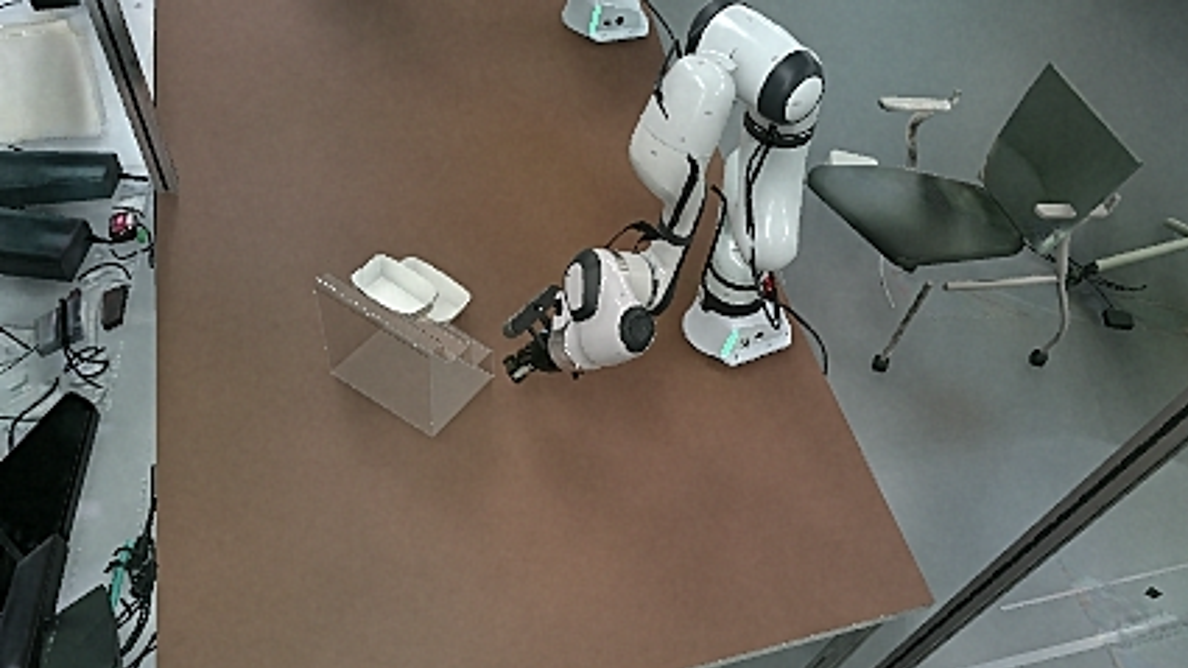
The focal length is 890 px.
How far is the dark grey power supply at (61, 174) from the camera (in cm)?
164.8
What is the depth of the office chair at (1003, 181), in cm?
232.6
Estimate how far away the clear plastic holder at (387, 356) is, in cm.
150.6
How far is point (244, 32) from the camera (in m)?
2.021
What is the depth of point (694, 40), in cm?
123.2
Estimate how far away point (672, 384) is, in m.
1.725
